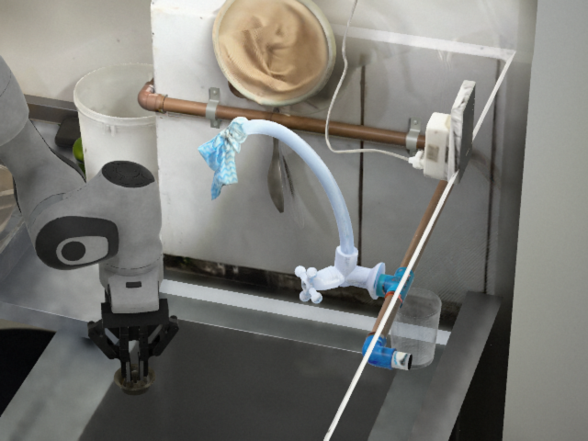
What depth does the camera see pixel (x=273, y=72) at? Approx. 3.15 m.
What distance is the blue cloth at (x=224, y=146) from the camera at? Approx. 2.83 m.
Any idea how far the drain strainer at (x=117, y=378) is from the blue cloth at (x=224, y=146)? Approx. 0.49 m.
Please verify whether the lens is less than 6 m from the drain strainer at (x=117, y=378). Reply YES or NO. YES.
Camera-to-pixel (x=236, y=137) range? Approx. 2.81 m.
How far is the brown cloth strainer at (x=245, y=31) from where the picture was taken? Approx. 3.13 m.
